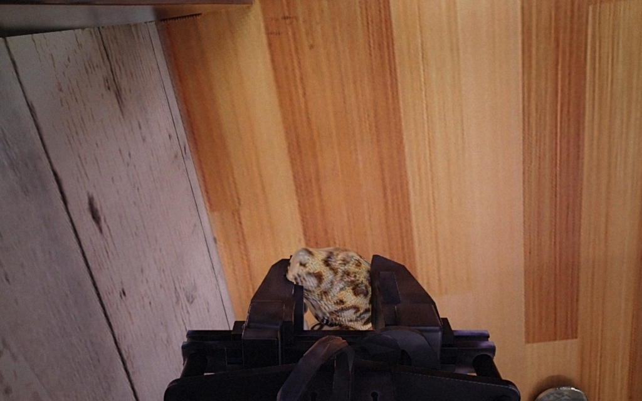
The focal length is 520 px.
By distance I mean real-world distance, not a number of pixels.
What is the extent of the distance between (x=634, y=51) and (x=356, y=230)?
0.518 feet

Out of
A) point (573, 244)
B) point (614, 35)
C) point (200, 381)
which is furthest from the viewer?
point (573, 244)

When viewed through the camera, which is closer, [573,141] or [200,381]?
[200,381]

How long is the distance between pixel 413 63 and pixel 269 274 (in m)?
0.125

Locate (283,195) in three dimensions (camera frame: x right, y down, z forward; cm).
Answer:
(-2.0, -0.2, 27.2)

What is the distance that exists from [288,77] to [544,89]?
0.123 m

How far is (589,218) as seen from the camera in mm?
272

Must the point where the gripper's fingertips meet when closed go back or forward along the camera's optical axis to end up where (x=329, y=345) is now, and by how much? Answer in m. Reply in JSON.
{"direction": "back", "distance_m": 0.103}

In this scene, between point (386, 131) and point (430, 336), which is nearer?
point (430, 336)

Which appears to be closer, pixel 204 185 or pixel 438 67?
pixel 438 67

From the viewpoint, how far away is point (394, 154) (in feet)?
0.860

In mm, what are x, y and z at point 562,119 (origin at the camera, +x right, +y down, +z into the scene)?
(119, -40, 253)

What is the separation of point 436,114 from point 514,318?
0.423ft

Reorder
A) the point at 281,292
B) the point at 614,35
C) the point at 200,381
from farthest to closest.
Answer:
the point at 614,35, the point at 281,292, the point at 200,381

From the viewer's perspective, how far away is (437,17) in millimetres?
238

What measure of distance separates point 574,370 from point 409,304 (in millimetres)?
198

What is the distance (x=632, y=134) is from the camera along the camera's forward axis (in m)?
0.255

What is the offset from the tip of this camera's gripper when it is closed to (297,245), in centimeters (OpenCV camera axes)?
(-1.9, -0.9, 7.6)

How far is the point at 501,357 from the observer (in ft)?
1.001

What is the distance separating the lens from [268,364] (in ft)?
0.512

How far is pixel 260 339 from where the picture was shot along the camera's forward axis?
153 millimetres

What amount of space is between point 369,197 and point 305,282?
0.097 m

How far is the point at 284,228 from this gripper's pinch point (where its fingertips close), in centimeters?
7.9

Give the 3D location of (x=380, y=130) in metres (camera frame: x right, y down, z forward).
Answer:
(0.030, -0.035, 0.258)

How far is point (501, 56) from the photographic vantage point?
9.58 inches

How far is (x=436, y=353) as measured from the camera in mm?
156

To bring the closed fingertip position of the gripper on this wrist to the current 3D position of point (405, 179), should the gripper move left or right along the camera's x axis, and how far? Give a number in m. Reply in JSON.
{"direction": "right", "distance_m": 0.038}
